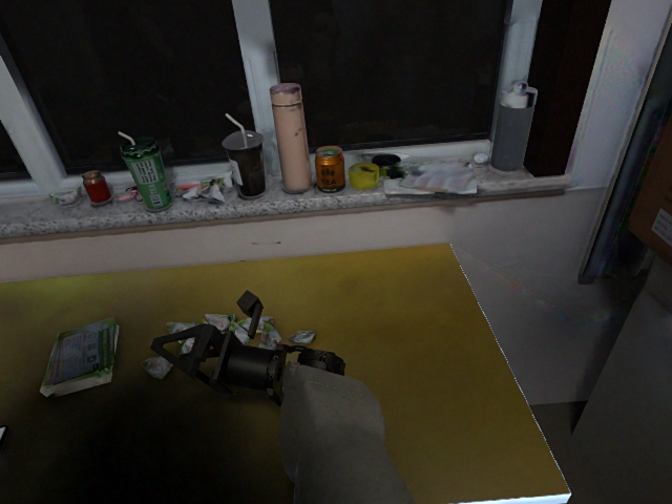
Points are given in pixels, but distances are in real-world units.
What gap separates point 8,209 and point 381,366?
0.941 m

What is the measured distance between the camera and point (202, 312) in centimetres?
93.1

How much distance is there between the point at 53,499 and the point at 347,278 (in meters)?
0.646

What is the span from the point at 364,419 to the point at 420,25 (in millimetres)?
823

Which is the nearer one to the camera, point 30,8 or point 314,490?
point 314,490

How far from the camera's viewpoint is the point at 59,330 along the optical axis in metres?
0.916

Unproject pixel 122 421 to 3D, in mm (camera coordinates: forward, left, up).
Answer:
(726, 364, -289)

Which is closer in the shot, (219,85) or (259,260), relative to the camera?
(219,85)

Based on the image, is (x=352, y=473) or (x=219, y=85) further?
(x=219, y=85)

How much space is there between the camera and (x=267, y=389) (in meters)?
0.560

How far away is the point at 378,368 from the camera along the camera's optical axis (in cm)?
77.9

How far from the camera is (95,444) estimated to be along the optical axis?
695 millimetres

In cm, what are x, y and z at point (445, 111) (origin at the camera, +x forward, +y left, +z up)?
(102.4, -26.3, 33.6)

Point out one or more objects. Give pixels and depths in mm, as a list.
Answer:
- tall beige cylinder [290, 169]: 953 mm
- orange tea can [328, 168]: 928 mm
- crumpled paper [152, 365]: 804 mm
- dark drink container [254, 185]: 958 mm

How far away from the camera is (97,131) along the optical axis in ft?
3.323

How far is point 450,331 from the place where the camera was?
2.751ft

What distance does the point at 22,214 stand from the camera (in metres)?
0.984

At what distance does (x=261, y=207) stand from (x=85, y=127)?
0.469 m
